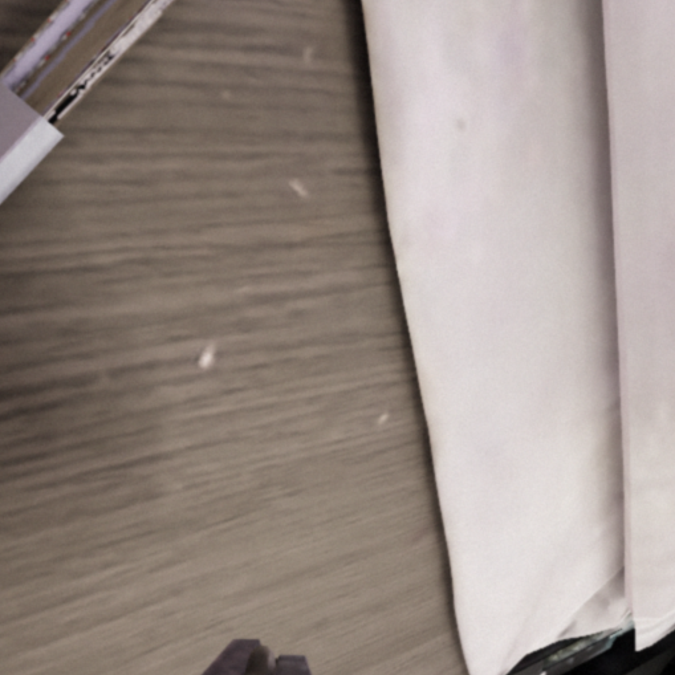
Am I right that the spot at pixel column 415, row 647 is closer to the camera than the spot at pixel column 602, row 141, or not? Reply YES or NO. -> NO
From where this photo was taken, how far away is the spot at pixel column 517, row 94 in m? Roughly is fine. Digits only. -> 0.15
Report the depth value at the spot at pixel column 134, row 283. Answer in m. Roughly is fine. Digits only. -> 0.13
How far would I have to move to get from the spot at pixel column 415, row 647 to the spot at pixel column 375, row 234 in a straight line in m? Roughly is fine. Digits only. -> 0.13
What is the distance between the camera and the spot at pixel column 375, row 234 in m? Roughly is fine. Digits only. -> 0.15
